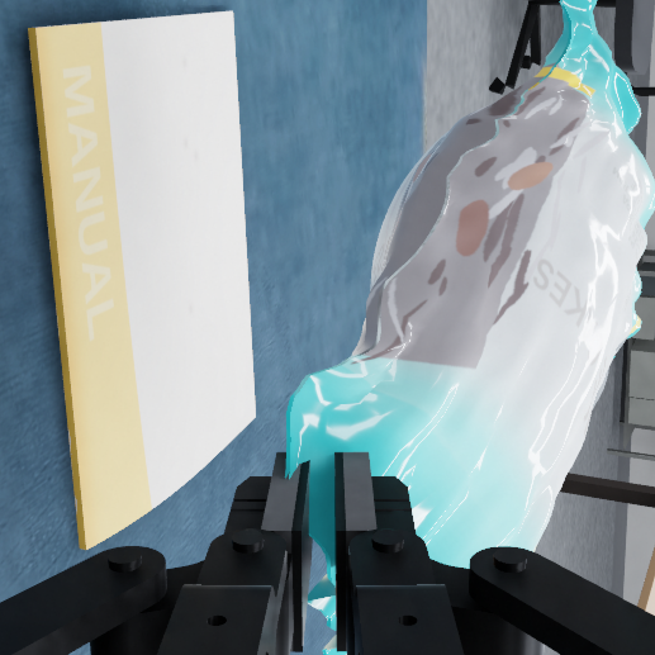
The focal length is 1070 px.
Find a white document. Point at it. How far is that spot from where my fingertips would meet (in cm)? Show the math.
Where the fingertips would meet: pixel (323, 513), depth ≈ 20.4 cm
White document: pixel (152, 181), depth ≈ 45.4 cm
Forward = object depth − fingertip depth = 45.4 − 20.4 = 25.0 cm
Right of the fingertips ≈ -7.8 cm
Down from the fingertips ≈ -9.1 cm
Total distance = √(forward² + right² + down²) = √(25.0² + (-7.8)² + (-9.1)²) = 27.7 cm
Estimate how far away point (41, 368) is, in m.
0.407
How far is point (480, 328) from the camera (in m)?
0.255
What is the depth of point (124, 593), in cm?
15.2
